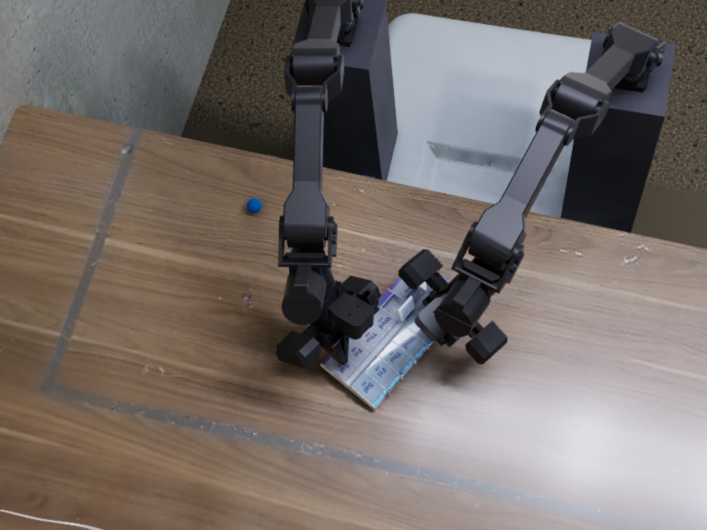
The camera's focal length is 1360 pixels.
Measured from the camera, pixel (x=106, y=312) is 2.19 m away.
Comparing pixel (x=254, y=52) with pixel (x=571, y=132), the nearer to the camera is pixel (x=571, y=132).
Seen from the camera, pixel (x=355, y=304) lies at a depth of 1.99 m.
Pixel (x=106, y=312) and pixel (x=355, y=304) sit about 0.44 m from each other.
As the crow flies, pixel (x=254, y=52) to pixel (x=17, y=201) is 1.19 m.
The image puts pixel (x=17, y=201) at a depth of 2.27 m.
